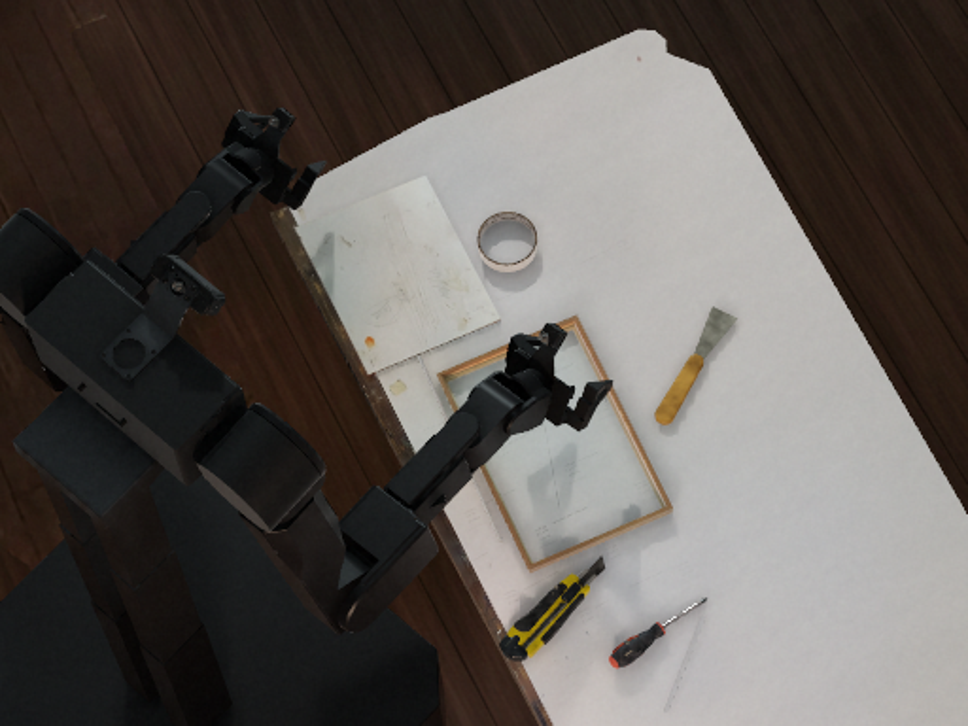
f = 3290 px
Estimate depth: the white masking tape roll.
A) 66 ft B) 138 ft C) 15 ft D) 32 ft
C)
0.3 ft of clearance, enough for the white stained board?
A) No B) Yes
A)
